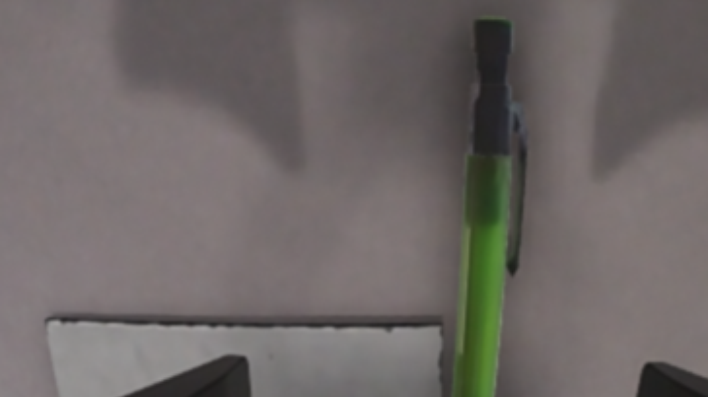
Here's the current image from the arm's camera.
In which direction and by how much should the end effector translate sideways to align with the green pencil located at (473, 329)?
1 cm to the right
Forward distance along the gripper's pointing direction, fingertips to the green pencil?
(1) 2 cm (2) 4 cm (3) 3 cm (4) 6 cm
(2) 4 cm
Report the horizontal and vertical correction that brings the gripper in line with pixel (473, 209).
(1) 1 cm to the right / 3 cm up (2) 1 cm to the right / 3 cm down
(1) 1 cm to the right / 3 cm up
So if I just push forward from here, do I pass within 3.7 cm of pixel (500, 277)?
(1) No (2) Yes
(2) Yes
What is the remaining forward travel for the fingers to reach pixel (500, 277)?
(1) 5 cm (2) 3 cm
(1) 5 cm
